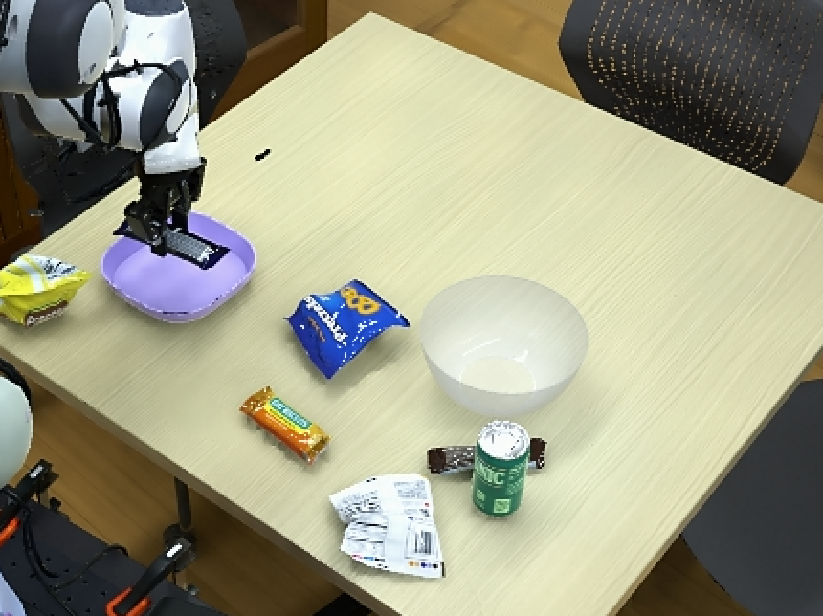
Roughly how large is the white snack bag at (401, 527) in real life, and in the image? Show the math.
Physical size ≈ 10.0 cm
Opposite edges: (344, 538), (434, 522)
Apparent size = sqrt((434 - 344)^2 + (538 - 522)^2) = 91 px
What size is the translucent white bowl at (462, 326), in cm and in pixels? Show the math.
Physical size ≈ 19.5 cm
Opposite edges: (423, 346), (587, 346)
Apparent size = 587 - 423 = 164 px
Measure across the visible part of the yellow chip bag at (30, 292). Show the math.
Physical size ≈ 8.9 cm
Opposite edges: (20, 323), (42, 256)
Apparent size = sqrt((42 - 20)^2 + (323 - 256)^2) = 71 px
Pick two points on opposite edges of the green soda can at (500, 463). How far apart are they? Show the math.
Physical size ≈ 11.0 cm
Opposite edges: (493, 516), (507, 421)
Apparent size = sqrt((507 - 493)^2 + (516 - 421)^2) = 96 px
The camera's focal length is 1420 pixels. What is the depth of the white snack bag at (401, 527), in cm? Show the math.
Distance = focal length * physical size / apparent size = 1420 * 10.0 / 91 = 156.0 cm
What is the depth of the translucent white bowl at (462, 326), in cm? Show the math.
Distance = focal length * physical size / apparent size = 1420 * 19.5 / 164 = 168.8 cm
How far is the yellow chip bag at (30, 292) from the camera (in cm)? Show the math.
Distance = focal length * physical size / apparent size = 1420 * 8.9 / 71 = 178.0 cm
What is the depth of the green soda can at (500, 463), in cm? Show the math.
Distance = focal length * physical size / apparent size = 1420 * 11.0 / 96 = 162.7 cm
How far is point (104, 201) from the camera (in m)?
2.001
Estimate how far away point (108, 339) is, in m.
1.803
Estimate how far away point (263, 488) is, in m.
1.624
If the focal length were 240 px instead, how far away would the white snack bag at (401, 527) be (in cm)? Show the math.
Distance = focal length * physical size / apparent size = 240 * 10.0 / 91 = 26.4 cm
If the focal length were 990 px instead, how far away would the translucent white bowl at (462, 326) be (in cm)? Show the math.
Distance = focal length * physical size / apparent size = 990 * 19.5 / 164 = 117.7 cm
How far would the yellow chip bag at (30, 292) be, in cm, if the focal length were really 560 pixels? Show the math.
Distance = focal length * physical size / apparent size = 560 * 8.9 / 71 = 70.2 cm
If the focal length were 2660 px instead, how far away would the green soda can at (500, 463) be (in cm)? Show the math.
Distance = focal length * physical size / apparent size = 2660 * 11.0 / 96 = 304.8 cm
